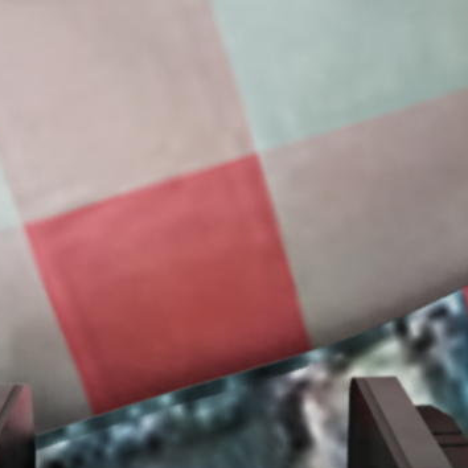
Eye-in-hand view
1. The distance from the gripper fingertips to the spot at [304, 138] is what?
2.1 inches.
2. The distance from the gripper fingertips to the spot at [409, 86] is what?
2.6 inches.
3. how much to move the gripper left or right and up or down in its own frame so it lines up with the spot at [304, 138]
Right by 0.7 inches / up by 1.8 inches.
